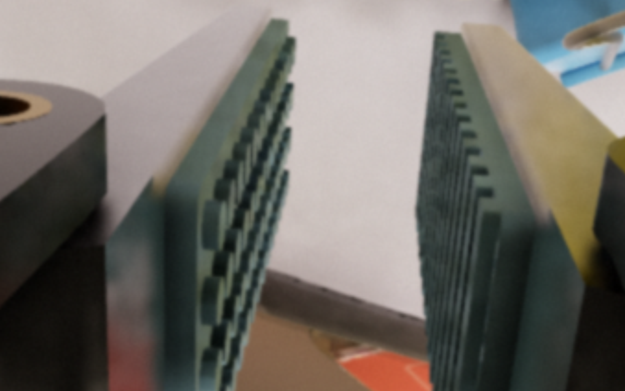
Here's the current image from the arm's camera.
camera-to-point at column 596, row 13 distance: 5.6 inches.
sensor-to-point at column 129, row 257 distance: 1.9 inches.
lens-to-point at column 222, row 213 distance: 2.3 inches.
